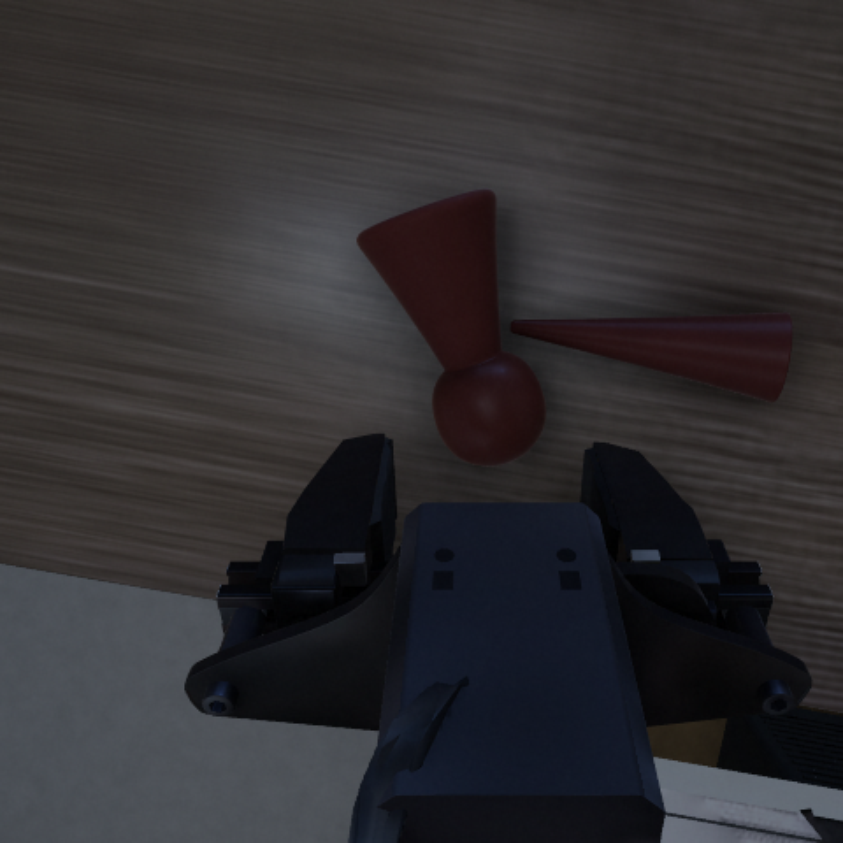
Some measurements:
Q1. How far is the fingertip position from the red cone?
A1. 0.070 meters

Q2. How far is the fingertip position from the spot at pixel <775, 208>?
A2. 0.117 meters

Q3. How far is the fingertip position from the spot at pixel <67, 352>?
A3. 0.138 meters

